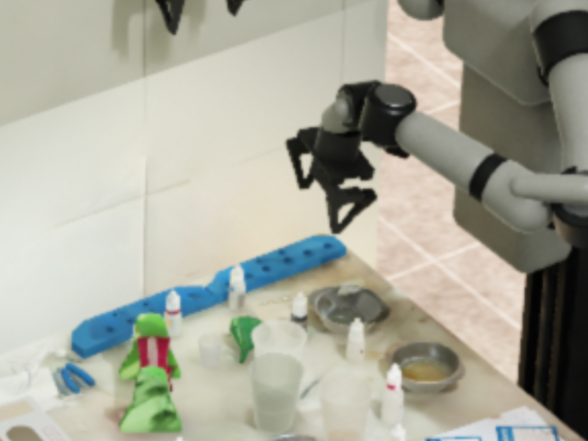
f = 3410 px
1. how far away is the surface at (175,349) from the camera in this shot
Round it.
about 446 centimetres
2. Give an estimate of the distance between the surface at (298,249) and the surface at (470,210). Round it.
about 24 centimetres
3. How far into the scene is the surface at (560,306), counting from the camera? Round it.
about 473 centimetres
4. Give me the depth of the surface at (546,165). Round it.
about 449 centimetres
